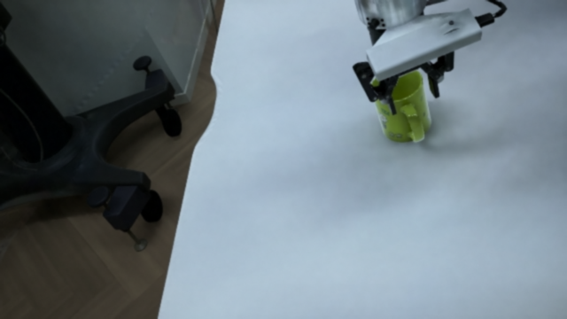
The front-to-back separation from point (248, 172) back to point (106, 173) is 1.0 m.
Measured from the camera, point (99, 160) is 2.1 m away.
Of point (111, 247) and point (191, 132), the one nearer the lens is point (111, 247).
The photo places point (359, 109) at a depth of 1.1 m.
